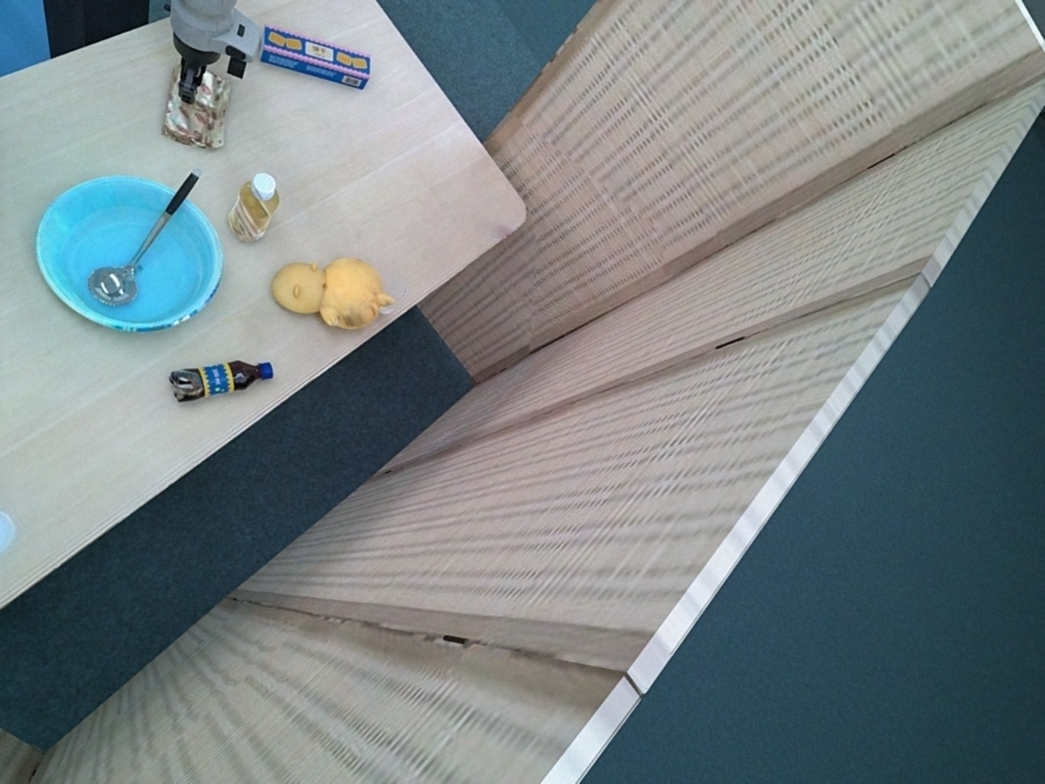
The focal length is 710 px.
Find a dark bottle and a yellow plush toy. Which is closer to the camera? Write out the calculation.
Dark bottle: pixel (184, 379), depth ≈ 117.8 cm
Yellow plush toy: pixel (355, 302), depth ≈ 129.9 cm
Depths: 117.8 < 129.9
Answer: dark bottle
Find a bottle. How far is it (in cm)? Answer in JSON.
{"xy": [242, 219], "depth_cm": 125.7}
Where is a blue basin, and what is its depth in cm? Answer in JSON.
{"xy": [167, 276], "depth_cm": 122.3}
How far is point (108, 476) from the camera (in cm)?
114.3
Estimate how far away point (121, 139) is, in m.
1.26
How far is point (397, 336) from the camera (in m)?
2.26
